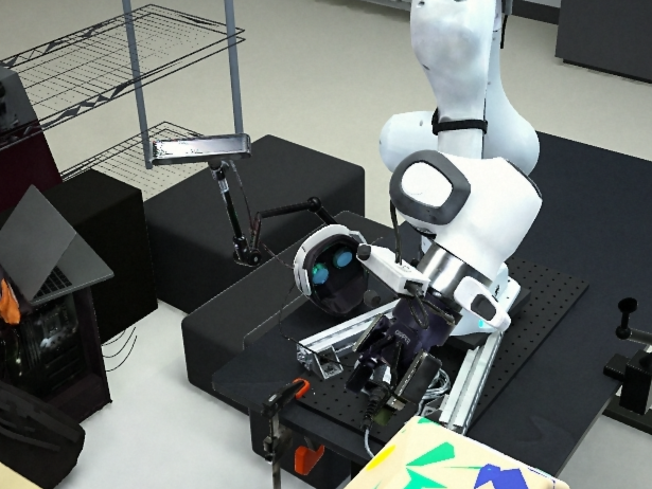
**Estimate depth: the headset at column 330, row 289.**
I'd say 1.85 m.

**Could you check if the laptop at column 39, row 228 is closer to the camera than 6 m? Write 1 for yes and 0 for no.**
1

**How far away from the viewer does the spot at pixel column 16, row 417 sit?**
It's roughly 2.24 m from the lens.

